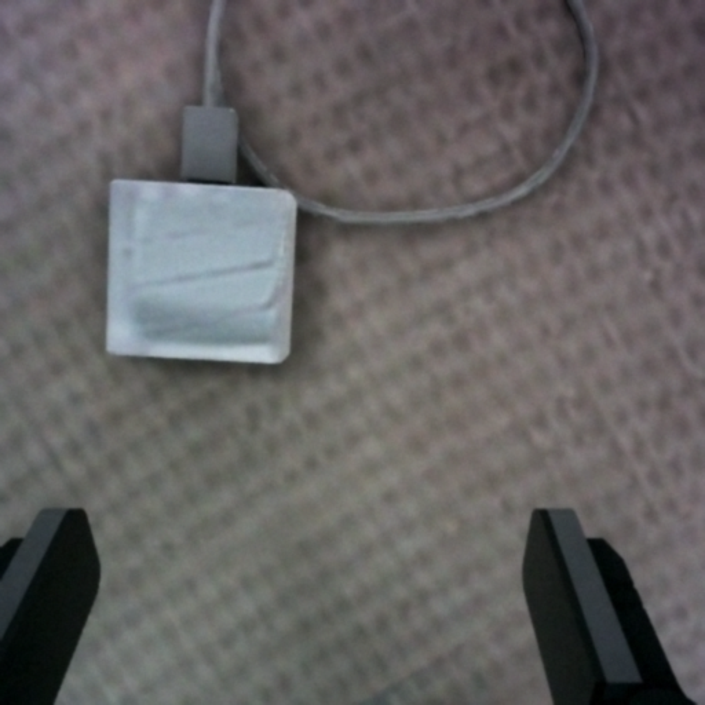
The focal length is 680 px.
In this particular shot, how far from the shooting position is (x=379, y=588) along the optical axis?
9.01 inches

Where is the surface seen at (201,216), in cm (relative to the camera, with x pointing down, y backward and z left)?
(-3.8, -19.0, 4.2)

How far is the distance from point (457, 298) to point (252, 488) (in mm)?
92

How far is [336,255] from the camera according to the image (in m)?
0.219

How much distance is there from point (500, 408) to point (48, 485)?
0.497 ft

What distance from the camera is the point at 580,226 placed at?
218 millimetres

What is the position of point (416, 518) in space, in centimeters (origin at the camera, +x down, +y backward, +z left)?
(5.5, -22.7, -2.1)

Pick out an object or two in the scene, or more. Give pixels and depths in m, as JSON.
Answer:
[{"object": "white charger block", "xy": [200, 289], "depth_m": 0.192}, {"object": "cable plug", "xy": [203, 123], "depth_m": 0.198}, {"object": "white cable", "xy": [338, 215], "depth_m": 0.214}]

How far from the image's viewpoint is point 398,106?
0.703 feet

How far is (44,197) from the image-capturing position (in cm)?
21.6

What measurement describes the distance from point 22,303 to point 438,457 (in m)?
0.144

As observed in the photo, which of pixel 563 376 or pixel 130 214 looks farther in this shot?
pixel 563 376

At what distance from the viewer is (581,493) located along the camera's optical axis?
227 millimetres

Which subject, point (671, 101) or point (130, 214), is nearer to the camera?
point (130, 214)

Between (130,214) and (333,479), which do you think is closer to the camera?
(130,214)

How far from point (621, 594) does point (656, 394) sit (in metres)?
0.126

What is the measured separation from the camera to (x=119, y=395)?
8.74 inches

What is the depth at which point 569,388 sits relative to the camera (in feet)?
0.733
